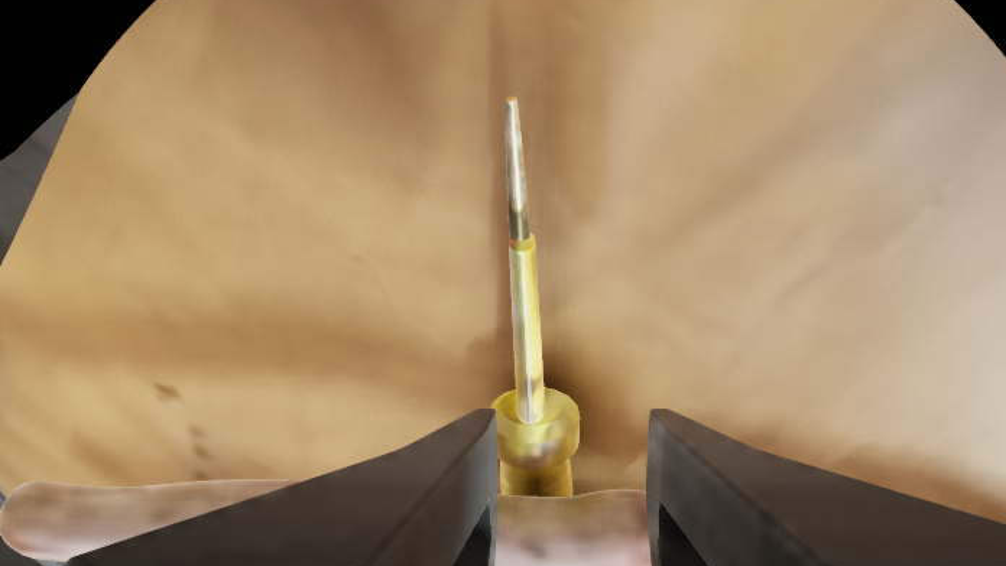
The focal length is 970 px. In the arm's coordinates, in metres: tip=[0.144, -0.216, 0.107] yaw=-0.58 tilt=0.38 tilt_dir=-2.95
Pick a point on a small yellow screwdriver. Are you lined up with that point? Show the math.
Small yellow screwdriver: pixel (545, 464)
Going straight down, the gripper lands at: (624, 312)
Gap right in the image ≈ -0.009 m
Gap up in the image ≈ -0.025 m
Image right, in the arm's axes = (cos(yaw), sin(yaw)) = (cos(-0.58), sin(-0.58)) = (0.836, -0.548)
Image up, in the arm's axes = (-sin(yaw), cos(yaw)) = (0.548, 0.836)
Move = gap right × image right + gap up × image up = -0.009 × (0.836, -0.548) + (-0.025) × (0.548, 0.836) = (-0.021, -0.016) m
New position = tip + move = (0.144, -0.216) + (-0.021, -0.016) = (0.123, -0.232) m
Length of the move = √((-0.021)² + (-0.016)²) = 0.026 m
Lined up (within 0.02 m)? 0.026 ≥ 0.02, so no
